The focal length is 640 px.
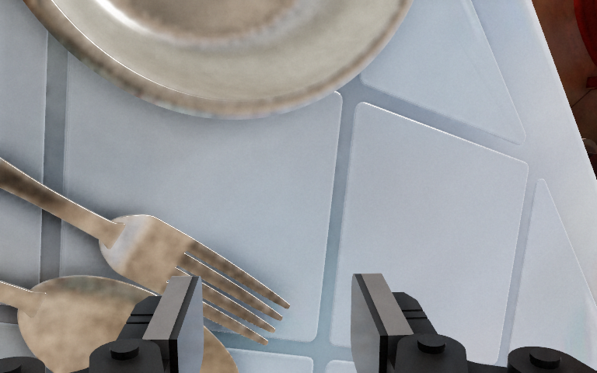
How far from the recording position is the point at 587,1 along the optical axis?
1207 millimetres

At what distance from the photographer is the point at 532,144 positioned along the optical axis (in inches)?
12.26

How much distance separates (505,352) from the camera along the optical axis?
332 millimetres

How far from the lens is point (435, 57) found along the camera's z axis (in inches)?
10.72

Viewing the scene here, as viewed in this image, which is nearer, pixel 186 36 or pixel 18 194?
pixel 18 194

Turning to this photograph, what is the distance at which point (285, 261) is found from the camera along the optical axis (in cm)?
25.7

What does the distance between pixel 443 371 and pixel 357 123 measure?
0.536ft

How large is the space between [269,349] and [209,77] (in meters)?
0.12

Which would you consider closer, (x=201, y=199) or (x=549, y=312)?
(x=201, y=199)

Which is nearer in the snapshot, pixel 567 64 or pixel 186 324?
pixel 186 324

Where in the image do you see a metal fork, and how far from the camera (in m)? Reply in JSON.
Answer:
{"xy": [138, 242], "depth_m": 0.225}

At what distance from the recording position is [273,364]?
0.866 ft

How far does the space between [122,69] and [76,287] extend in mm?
79

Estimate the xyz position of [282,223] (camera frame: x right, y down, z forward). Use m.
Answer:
(-0.006, 0.014, 0.253)

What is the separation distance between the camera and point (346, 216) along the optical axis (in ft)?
0.88

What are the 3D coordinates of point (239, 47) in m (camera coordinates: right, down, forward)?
(-0.021, -0.049, 0.226)

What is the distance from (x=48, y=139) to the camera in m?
0.21

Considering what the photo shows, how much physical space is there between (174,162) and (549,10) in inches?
49.87
